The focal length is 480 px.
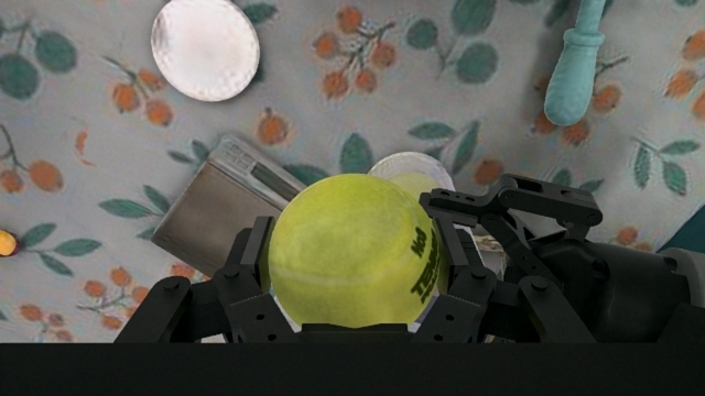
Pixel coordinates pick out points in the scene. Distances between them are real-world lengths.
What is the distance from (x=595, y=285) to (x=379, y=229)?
200mm

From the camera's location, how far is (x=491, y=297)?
0.157m

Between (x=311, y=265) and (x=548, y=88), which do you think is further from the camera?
(x=548, y=88)

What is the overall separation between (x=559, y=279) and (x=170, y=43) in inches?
12.12

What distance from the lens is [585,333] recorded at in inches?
5.36

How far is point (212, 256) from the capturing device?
426 mm

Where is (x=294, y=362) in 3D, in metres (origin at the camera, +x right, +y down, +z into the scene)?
(-0.005, 0.014, 0.041)

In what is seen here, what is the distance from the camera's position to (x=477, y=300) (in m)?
0.149

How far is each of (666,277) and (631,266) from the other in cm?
2.0

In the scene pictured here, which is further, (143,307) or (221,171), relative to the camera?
(221,171)

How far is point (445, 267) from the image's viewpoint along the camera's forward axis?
0.175m

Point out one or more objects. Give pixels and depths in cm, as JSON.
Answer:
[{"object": "white round lid", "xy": [214, 46], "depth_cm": 34.8}, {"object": "yellow tennis ball", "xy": [368, 265], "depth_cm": 15.9}]

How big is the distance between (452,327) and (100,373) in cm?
10.5

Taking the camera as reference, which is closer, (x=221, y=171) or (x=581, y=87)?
(x=581, y=87)

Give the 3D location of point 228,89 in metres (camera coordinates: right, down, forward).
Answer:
(-0.093, -0.081, 0.363)

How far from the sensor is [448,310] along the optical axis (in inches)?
5.41

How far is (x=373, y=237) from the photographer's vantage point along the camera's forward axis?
161 mm

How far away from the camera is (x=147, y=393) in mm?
38
